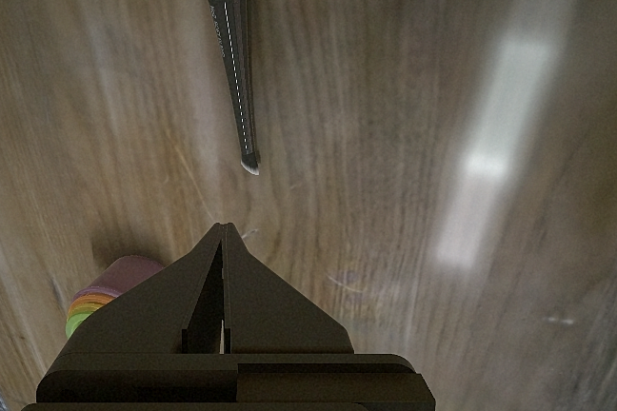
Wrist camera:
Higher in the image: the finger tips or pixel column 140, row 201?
Pixel column 140, row 201.

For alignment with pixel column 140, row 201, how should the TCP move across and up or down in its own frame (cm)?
Left 5.6 cm, down 2.4 cm.

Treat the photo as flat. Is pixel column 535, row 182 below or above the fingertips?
Above.

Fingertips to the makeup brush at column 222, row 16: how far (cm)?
10.3 cm.

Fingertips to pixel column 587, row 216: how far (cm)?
16.3 cm.

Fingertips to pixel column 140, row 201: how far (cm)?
16.2 cm.

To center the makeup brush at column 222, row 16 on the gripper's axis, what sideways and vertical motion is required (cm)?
Left 0.4 cm, up 7.1 cm.

